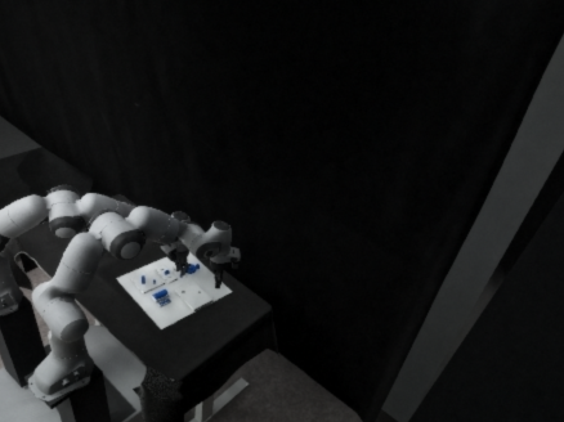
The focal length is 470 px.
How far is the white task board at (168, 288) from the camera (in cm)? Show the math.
True size ≈ 38.3 cm
Endpoints: (138, 304), (207, 268)
Apparent size = √((207 − 138)² + (304 − 268)²) = 78 px
Depth = focal length × true size ÷ apparent size = 470 × 38.3 ÷ 78 = 230.8 cm
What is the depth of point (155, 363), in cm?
191.7
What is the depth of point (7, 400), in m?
2.19
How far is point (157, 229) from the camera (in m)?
1.64
